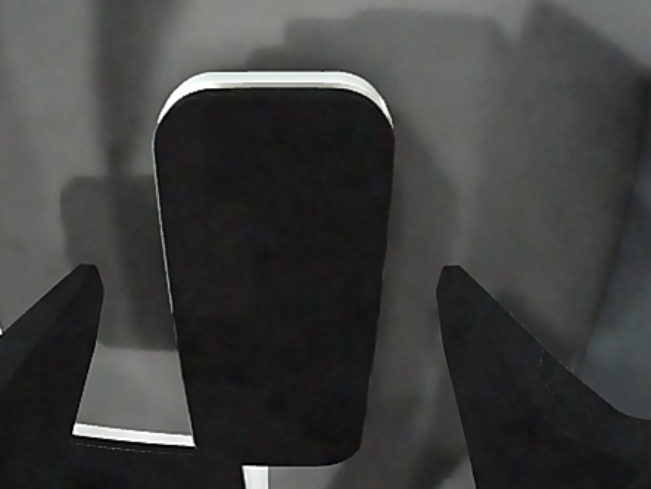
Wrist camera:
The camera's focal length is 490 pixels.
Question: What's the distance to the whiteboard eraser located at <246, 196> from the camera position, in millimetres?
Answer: 113 millimetres

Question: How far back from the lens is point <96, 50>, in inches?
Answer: 4.8 inches

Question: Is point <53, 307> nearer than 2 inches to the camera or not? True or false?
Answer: False

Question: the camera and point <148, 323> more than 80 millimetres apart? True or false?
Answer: True

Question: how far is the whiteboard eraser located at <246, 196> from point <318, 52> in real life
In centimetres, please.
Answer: 4.8 centimetres

